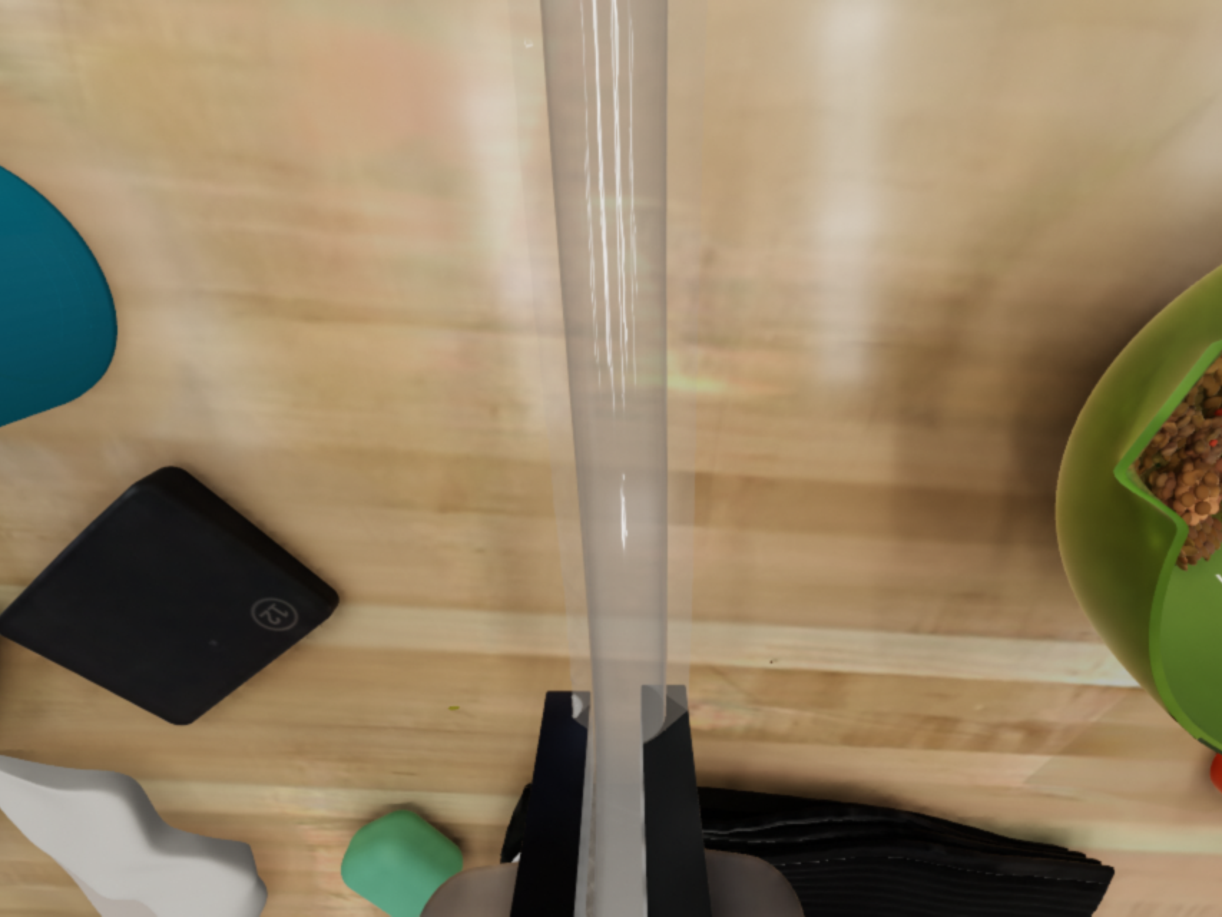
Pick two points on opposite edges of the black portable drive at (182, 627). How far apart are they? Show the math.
Physical size ≈ 9.6 cm
Edges: (83, 530), (241, 684)
Size in the image = √((241 − 83)² + (684 − 530)²) = 221 px
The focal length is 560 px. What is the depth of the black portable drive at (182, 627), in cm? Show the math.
Distance = focal length × physical size / size in the image = 560 × 9.6 / 221 = 24.3 cm
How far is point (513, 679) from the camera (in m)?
0.282
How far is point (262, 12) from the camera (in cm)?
16.9
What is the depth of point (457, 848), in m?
0.328
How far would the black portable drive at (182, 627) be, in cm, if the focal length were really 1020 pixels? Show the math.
Distance = focal length × physical size / size in the image = 1020 × 9.6 / 221 = 44.3 cm
